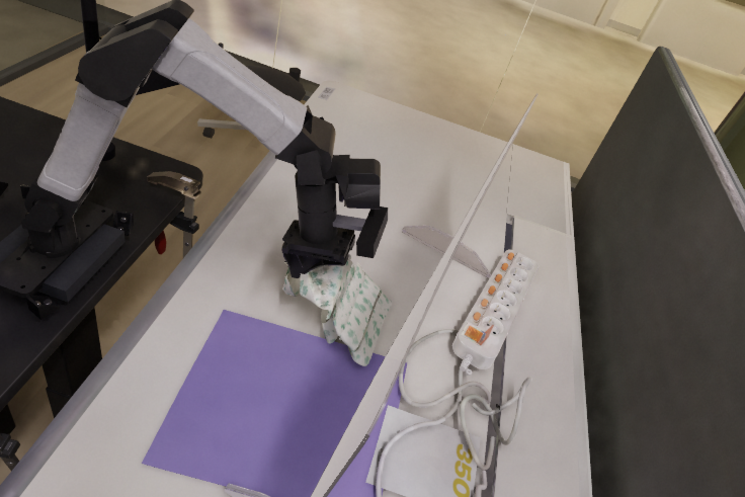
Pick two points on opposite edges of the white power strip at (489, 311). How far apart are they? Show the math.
Real size ~ 7.3 cm
Edges: (474, 304), (512, 323)
Apparent size = sqrt((512 - 474)**2 + (323 - 304)**2) = 42 px
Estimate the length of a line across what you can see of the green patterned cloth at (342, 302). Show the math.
Real size ~ 11.2 cm
Edges: (321, 320), (371, 278)
Apparent size = sqrt((371 - 321)**2 + (320 - 278)**2) = 65 px
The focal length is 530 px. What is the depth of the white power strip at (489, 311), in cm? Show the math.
Distance = focal length * real size / apparent size = 530 * 7.3 / 42 = 92.1 cm
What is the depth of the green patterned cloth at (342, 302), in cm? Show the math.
Distance = focal length * real size / apparent size = 530 * 11.2 / 65 = 91.3 cm
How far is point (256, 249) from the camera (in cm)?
100.8
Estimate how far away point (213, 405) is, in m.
0.762
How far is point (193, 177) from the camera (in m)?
1.100
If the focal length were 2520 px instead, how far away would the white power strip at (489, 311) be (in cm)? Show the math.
Distance = focal length * real size / apparent size = 2520 * 7.3 / 42 = 438.0 cm
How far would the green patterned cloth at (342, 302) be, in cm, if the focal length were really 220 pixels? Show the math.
Distance = focal length * real size / apparent size = 220 * 11.2 / 65 = 37.9 cm
